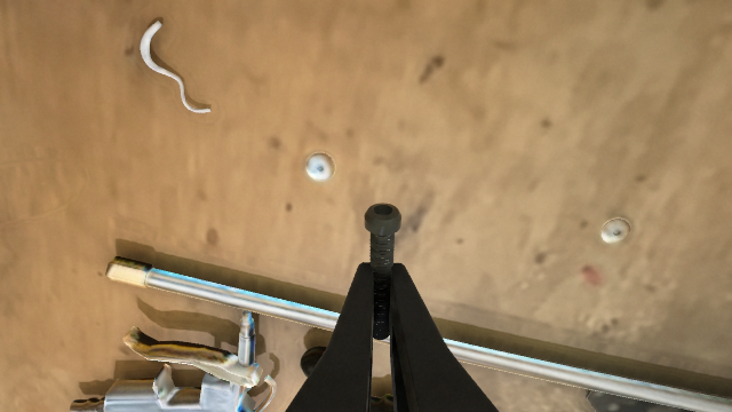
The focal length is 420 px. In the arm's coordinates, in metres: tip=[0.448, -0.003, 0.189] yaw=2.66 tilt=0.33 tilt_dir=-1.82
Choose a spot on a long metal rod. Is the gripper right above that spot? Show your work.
Long metal rod: at (610, 383)
Spot straight below the gripper: (390, 168)
Offset right in the picture ≈ 0.118 m
Offset up in the picture ≈ -0.111 m
Picture right, in the arm's axes = (cos(yaw), sin(yaw)) = (cos(2.66), sin(2.66)) = (-0.886, 0.463)
Picture up, in the arm's axes = (-sin(yaw), cos(yaw)) = (-0.463, -0.886)
Move = offset right × picture right + offset up × picture up = 0.118 × (-0.886, 0.463) + (-0.111) × (-0.463, -0.886) = (-0.053, 0.153) m
New position = tip + move = (0.448, -0.003) + (-0.053, 0.153) = (0.395, 0.150) m
Length of the move = √((-0.053)² + 0.153²) = 0.162 m
Lined up (within 0.02 m)? 0.162 ≥ 0.02, so no
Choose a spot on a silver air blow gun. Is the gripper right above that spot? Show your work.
Silver air blow gun: at (227, 373)
Spot straight below the gripper: (390, 168)
Offset right in the picture ≈ -0.085 m
Offset up in the picture ≈ -0.113 m
Picture right, in the arm's axes = (cos(yaw), sin(yaw)) = (cos(2.66), sin(2.66)) = (-0.886, 0.463)
Picture up, in the arm's axes = (-sin(yaw), cos(yaw)) = (-0.463, -0.886)
Move = offset right × picture right + offset up × picture up = -0.085 × (-0.886, 0.463) + (-0.113) × (-0.463, -0.886) = (0.128, 0.061) m
New position = tip + move = (0.448, -0.003) + (0.128, 0.061) = (0.576, 0.058) m
Length of the move = √(0.128² + 0.061²) = 0.142 m
Lined up (within 0.02 m)? 0.142 ≥ 0.02, so no
